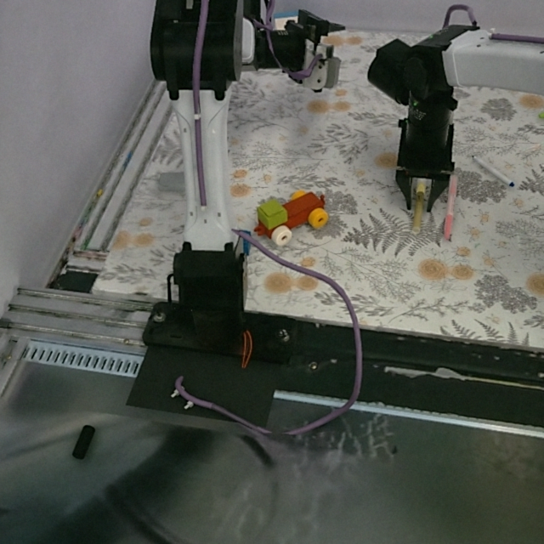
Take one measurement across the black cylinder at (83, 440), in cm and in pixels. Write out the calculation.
Physical span ≈ 4.1 cm
Edge pixels: (76, 458), (90, 425)
Span in pixels = sqrt((90 - 76)^2 + (458 - 425)^2) = 36 px
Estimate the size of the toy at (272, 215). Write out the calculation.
Physical span ≈ 3.6 cm
Edge pixels: (266, 202), (277, 225)
Span in pixels = sqrt((277 - 266)^2 + (225 - 202)^2) = 25 px
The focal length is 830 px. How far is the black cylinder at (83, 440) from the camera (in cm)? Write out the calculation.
Distance from the camera = focal length * physical span / span in pixels = 830 * 4.1 / 36 = 94.5 cm
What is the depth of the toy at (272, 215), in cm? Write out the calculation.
Distance from the camera = focal length * physical span / span in pixels = 830 * 3.6 / 25 = 119.5 cm
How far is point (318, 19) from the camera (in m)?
1.202
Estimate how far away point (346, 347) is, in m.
1.077
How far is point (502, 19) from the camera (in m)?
1.535
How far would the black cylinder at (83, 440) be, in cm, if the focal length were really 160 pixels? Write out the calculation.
Distance from the camera = focal length * physical span / span in pixels = 160 * 4.1 / 36 = 18.2 cm
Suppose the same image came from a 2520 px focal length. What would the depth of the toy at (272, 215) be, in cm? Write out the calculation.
Distance from the camera = focal length * physical span / span in pixels = 2520 * 3.6 / 25 = 362.9 cm
